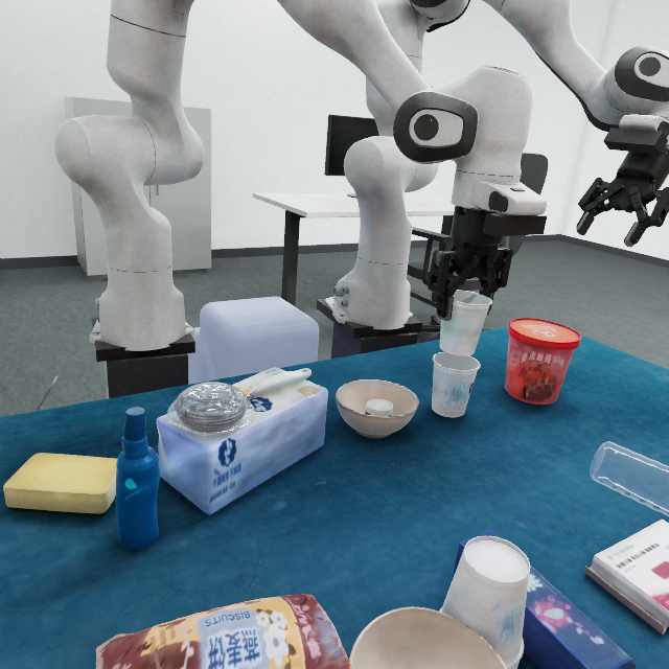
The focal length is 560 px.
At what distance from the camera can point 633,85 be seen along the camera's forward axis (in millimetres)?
915

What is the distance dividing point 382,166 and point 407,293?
0.304 meters

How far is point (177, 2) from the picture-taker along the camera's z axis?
80.0 centimetres

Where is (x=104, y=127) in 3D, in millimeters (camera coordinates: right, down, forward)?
(-349, -315, 847)

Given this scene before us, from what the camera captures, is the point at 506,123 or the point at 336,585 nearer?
the point at 336,585

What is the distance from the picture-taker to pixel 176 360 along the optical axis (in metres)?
1.025

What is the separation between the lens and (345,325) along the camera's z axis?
3.970 feet

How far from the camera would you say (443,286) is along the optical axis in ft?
2.599

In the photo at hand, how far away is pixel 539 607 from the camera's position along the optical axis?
0.483 m

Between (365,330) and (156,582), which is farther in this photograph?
(365,330)

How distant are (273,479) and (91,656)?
0.282 metres

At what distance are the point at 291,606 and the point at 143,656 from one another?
0.105 m

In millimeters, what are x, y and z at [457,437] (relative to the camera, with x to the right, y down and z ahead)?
(182, 152, 826)

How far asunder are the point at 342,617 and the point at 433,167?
91.5 centimetres

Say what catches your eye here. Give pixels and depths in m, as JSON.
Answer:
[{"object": "clear plastic bottle", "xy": [645, 483], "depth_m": 0.681}, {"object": "white cup", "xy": [461, 324], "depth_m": 0.823}, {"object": "grey round dome", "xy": [208, 407], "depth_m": 0.606}, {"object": "yellow sponge", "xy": [41, 479], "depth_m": 0.611}]

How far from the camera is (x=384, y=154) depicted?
3.393 feet

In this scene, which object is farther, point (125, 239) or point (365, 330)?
point (365, 330)

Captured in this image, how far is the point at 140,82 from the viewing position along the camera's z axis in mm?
835
